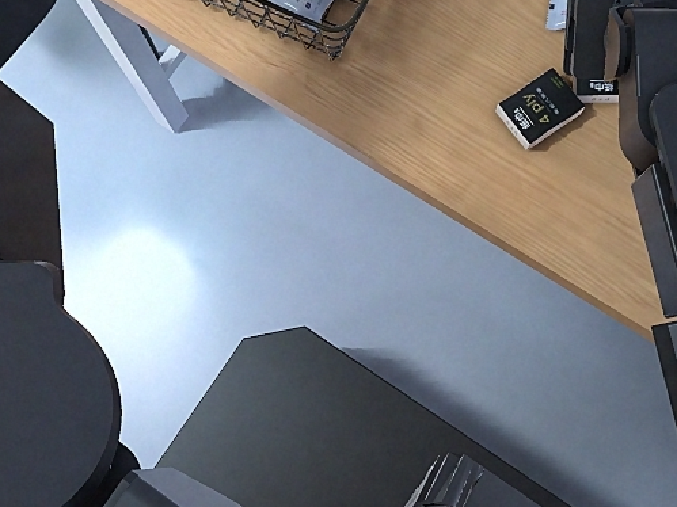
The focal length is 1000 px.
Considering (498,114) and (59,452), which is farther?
(498,114)

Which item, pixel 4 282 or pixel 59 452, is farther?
pixel 4 282

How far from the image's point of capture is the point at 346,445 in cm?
136.0

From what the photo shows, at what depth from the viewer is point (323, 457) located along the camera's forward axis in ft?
4.455

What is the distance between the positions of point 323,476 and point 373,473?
0.067 meters

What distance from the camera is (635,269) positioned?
88.9cm

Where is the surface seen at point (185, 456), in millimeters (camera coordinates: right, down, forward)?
(-208, 274, 1365)

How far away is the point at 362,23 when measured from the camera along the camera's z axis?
37.13 inches

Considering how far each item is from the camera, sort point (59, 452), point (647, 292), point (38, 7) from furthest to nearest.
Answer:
1. point (647, 292)
2. point (38, 7)
3. point (59, 452)

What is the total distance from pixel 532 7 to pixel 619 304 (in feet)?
0.952

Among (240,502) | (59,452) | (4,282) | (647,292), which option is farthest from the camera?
(240,502)

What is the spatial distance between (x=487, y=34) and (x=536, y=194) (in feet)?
0.529

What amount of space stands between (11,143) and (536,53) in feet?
1.920

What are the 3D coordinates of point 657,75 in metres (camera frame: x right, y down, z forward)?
(0.217, -0.122, 0.680)

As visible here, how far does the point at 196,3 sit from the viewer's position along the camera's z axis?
0.954m

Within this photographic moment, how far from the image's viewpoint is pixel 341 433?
4.472 feet

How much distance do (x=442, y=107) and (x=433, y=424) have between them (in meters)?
0.570

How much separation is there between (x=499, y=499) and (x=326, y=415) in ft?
3.522

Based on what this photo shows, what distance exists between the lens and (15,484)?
1.147 ft

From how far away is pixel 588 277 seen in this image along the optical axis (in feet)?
2.916

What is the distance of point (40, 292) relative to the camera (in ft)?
1.329

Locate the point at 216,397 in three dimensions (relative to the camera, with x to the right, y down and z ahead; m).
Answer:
(-0.168, 0.198, 1.378)
